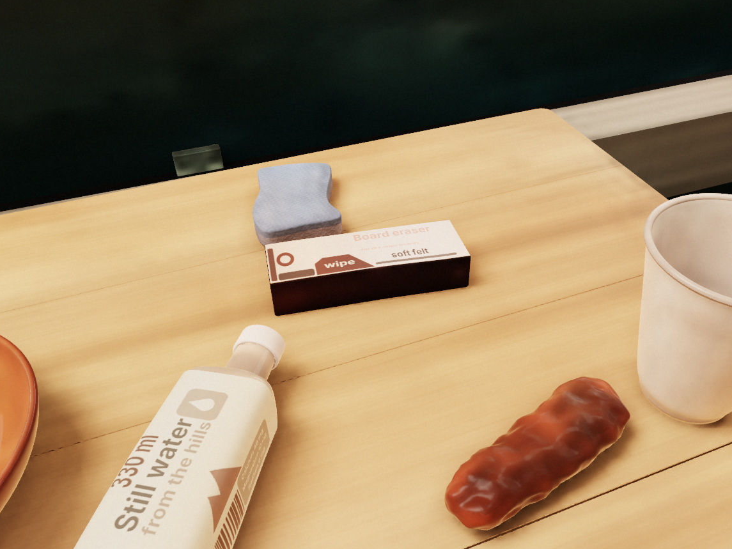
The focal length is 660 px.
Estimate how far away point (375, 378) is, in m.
0.455
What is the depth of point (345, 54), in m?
0.811
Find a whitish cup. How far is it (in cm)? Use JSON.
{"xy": [684, 305], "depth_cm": 35.7}
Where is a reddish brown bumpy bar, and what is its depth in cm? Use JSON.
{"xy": [509, 477], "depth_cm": 36.0}
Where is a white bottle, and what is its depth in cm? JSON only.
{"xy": [187, 491], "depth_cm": 32.9}
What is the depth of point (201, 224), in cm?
60.4
